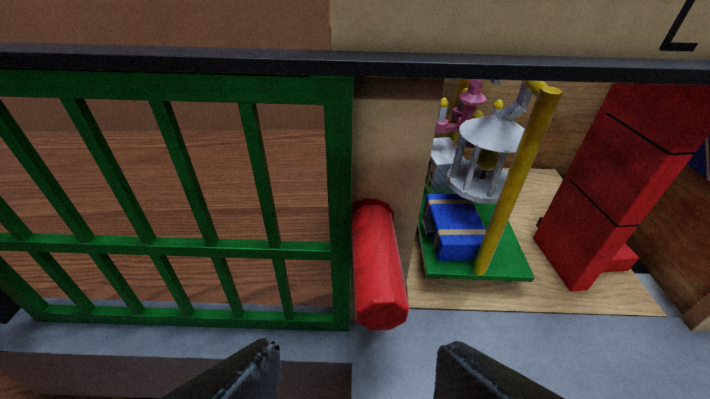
The long red toy at (627, 161) sits 0.150 metres from the camera.
Measured point to point, the green toy platform at (509, 256) and the point at (699, 204) are 0.105 metres apart.
In the real scene, the light grey round toy at (487, 168) and the long red toy at (627, 161) are separated by 0.059 metres, point to point.
Checking the point at (595, 101) against the light grey round toy at (487, 168), the farther from the camera turns out to be the point at (595, 101).
Of the point at (192, 368) and the point at (273, 115), the more remote from the camera is the point at (273, 115).
In the depth comparison of the point at (508, 200) and the point at (194, 84), the closer one is the point at (194, 84).
